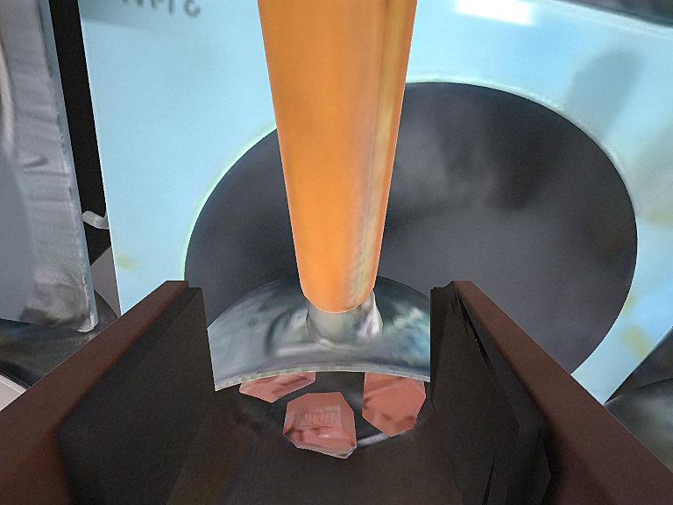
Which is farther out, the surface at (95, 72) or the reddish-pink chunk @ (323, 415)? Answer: reddish-pink chunk @ (323, 415)
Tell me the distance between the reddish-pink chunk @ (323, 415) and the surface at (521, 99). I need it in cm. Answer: 20
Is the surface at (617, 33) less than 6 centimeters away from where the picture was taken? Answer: Nope
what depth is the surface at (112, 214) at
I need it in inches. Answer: 7
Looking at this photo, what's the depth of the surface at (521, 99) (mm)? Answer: 157
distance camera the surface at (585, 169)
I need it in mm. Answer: 173
